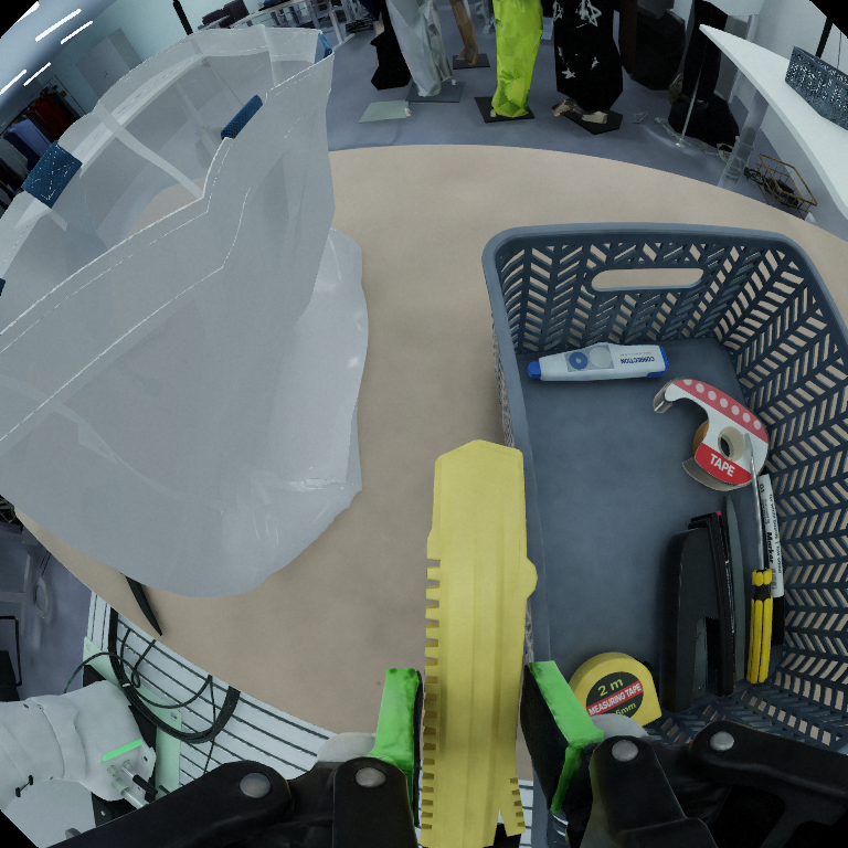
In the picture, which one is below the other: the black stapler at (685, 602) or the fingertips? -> In the picture, the fingertips are below the black stapler at (685, 602).
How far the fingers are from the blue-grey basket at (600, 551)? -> 17.9 centimetres away.
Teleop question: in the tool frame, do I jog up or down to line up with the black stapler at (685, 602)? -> Shift down.
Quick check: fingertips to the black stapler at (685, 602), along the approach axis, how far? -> Looks like 10.1 centimetres.
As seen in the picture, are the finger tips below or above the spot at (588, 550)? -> The finger tips appear below the spot at (588, 550) in the picture.
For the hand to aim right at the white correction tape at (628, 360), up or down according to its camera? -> Needs to go up.
